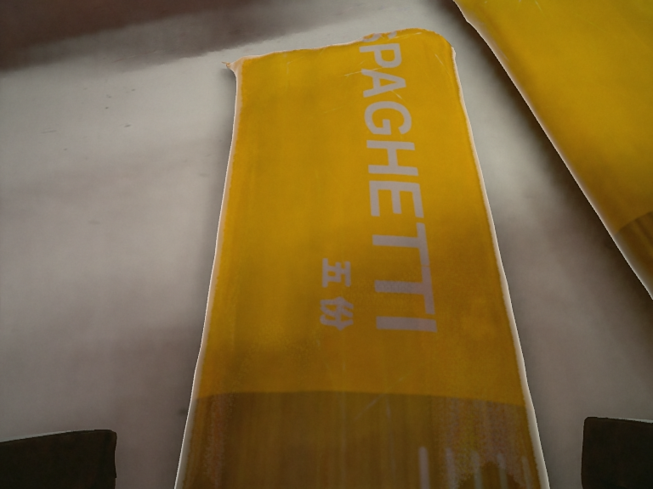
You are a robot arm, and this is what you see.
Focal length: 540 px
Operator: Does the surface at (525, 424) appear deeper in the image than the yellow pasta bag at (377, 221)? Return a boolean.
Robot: false
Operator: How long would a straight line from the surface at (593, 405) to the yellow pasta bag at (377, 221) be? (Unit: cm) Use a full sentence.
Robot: A straight line from the surface at (593, 405) to the yellow pasta bag at (377, 221) would be 7.5 cm long.
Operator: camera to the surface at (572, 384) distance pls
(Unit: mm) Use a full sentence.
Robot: Along the camera's viewing axis, the surface at (572, 384) is 145 mm out.
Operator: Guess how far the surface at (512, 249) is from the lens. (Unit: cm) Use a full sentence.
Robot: The estimated depth of the surface at (512, 249) from the camera is 17.2 cm.
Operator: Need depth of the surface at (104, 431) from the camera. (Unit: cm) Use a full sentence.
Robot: The range from the camera to the surface at (104, 431) is 9.6 cm.
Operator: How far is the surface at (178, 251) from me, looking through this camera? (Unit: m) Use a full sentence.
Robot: Seen from the camera, the surface at (178, 251) lies at a depth of 0.176 m.
